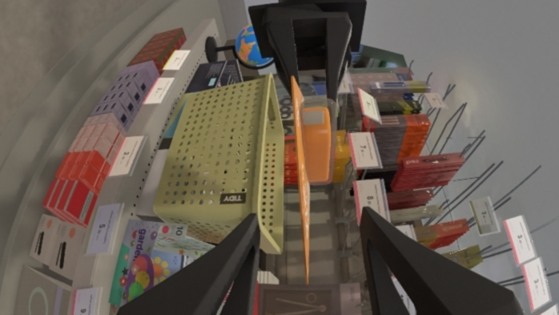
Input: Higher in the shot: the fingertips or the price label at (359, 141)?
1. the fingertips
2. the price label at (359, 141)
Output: 2.
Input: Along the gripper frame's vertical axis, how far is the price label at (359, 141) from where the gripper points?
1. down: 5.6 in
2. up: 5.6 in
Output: 1.
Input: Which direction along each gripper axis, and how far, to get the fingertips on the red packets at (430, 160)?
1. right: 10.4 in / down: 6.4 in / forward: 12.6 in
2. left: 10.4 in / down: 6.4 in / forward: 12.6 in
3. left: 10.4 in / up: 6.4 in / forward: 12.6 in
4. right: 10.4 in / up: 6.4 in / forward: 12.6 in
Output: 1.
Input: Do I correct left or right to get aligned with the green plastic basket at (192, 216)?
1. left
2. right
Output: 1.
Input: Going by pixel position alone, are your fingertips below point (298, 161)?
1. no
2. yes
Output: 2.
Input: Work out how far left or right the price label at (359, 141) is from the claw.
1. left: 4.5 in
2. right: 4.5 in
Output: 2.
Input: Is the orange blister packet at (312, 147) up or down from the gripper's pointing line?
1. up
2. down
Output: 1.
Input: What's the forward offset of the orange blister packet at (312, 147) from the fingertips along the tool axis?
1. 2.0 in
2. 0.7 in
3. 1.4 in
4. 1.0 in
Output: 1.
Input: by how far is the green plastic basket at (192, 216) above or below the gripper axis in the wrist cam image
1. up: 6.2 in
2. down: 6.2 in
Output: 2.
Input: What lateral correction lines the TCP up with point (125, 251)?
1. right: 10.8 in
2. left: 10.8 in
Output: 2.
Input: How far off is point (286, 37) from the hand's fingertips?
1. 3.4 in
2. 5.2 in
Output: 2.
